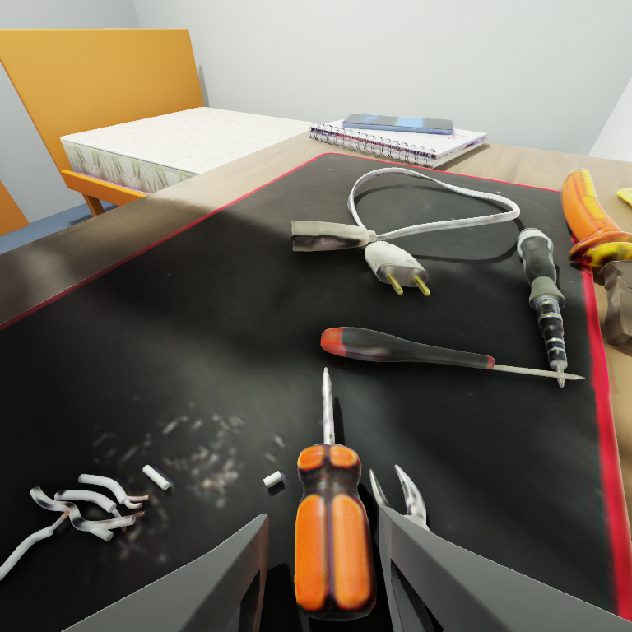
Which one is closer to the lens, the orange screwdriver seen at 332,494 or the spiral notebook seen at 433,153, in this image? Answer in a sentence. Of the spiral notebook seen at 433,153 and the orange screwdriver seen at 332,494, the one nearer the lens is the orange screwdriver.
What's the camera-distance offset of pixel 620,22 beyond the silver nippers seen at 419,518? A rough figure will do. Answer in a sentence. The depth of pixel 620,22 minus the depth of the silver nippers seen at 419,518 comes out to 98 cm.
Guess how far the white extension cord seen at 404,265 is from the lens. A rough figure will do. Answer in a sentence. In camera coordinates, the white extension cord seen at 404,265 has a depth of 20 cm.
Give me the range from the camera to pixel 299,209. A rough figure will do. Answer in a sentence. The estimated depth of pixel 299,209 from the camera is 30 cm.
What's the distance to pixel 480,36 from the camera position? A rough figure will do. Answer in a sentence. The distance between the lens and pixel 480,36 is 128 cm.
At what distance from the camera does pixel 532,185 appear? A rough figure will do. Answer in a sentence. The range from the camera to pixel 532,185 is 35 cm.
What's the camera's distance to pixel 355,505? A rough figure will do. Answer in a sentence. Pixel 355,505 has a depth from the camera of 10 cm.
